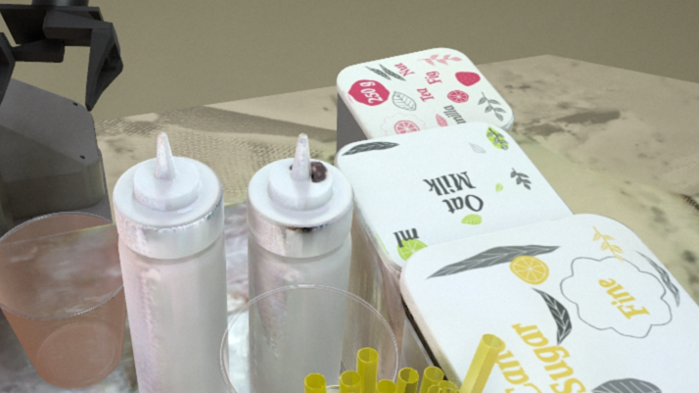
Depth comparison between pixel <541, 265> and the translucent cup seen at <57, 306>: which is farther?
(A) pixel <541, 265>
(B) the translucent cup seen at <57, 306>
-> (B) the translucent cup seen at <57, 306>
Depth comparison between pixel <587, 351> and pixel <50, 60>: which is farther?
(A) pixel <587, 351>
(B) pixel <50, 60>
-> (B) pixel <50, 60>
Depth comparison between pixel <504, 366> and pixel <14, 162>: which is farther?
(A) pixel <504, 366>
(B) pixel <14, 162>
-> (B) pixel <14, 162>
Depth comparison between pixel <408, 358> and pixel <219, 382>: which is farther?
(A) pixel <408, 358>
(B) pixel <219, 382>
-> (B) pixel <219, 382>
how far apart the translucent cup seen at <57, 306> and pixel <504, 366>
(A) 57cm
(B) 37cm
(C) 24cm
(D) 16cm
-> (B) 37cm
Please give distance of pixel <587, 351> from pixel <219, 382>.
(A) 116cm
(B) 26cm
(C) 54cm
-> (B) 26cm
